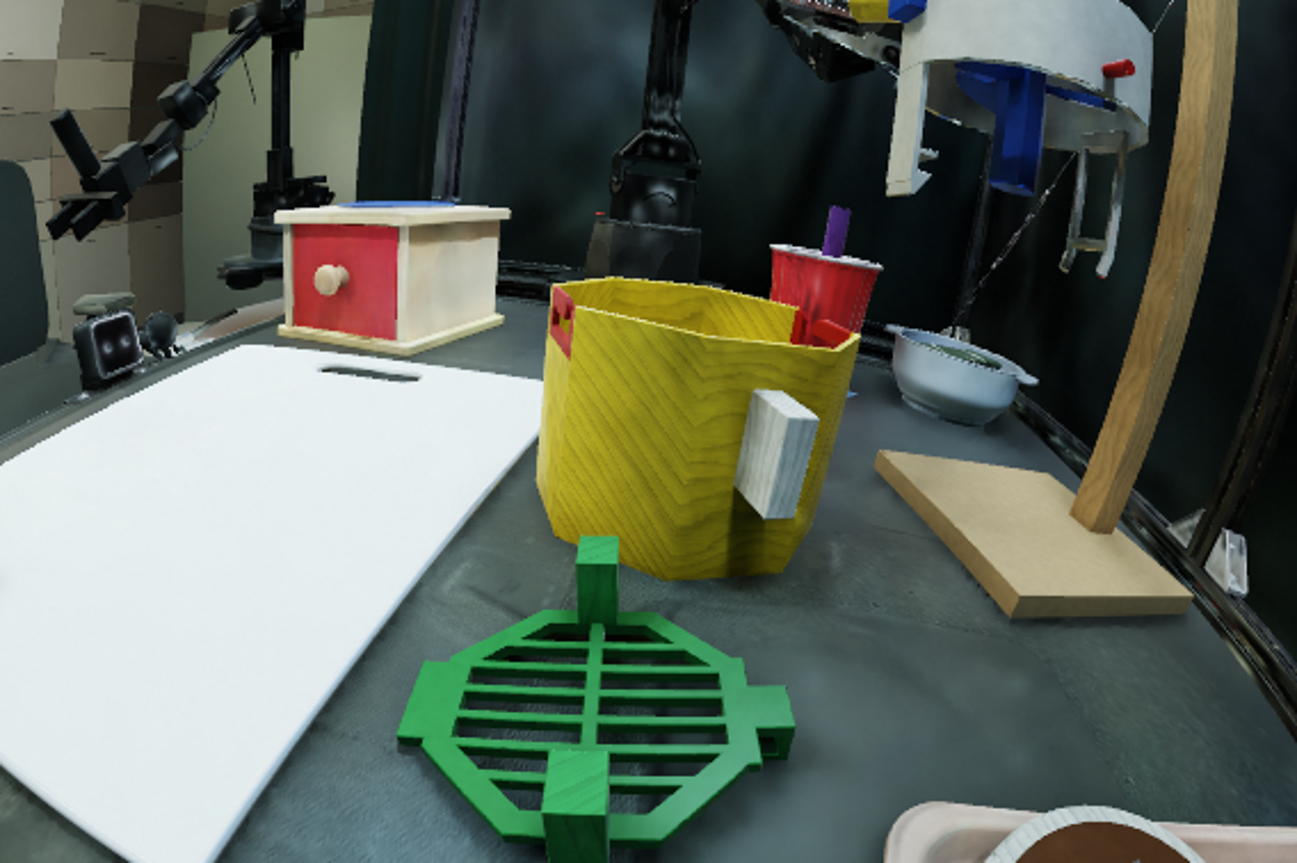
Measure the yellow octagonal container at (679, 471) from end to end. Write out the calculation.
Physical size ≈ 12.0 cm
Edge pixels: (541, 399), (828, 467)
Apparent size = √((828 - 541)² + (467 - 399)²) = 295 px
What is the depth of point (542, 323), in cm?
59.7
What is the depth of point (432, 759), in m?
0.15
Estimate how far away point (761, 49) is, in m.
0.73
